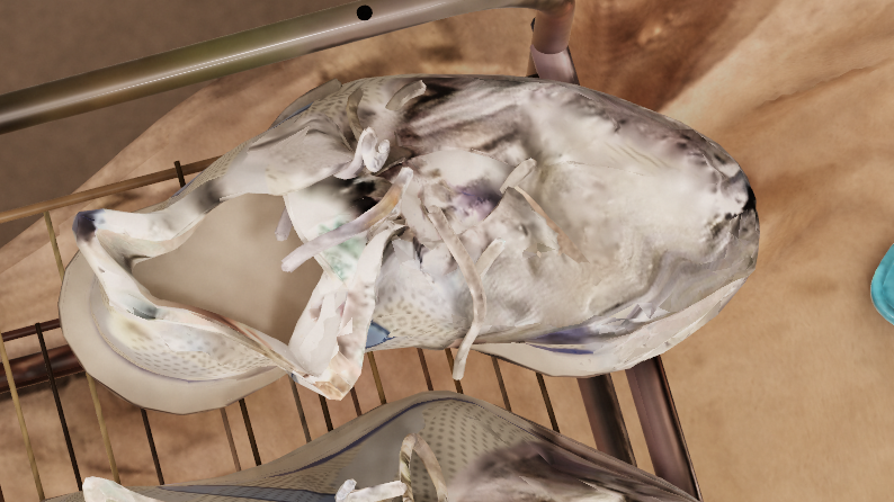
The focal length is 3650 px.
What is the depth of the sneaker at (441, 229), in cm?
131.3
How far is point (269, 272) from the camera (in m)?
1.31
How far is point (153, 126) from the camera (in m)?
1.70
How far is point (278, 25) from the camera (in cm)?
128.0
